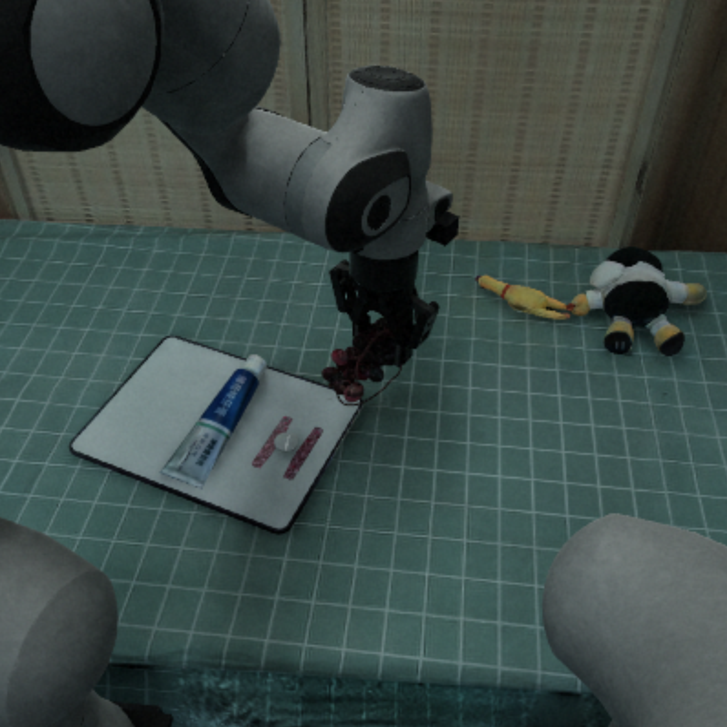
Camera distance of the small whiteboard @ (x=187, y=386)? -> 1049 millimetres
At what distance from the camera does the yellow rubber chicken @ (x=516, y=295) appear? -> 1152 millimetres
Depth check: is the spot at (x=631, y=196) in front of the spot at (x=583, y=411) from the camera's point of view? Write 1 for yes and 0 for no. -> 0
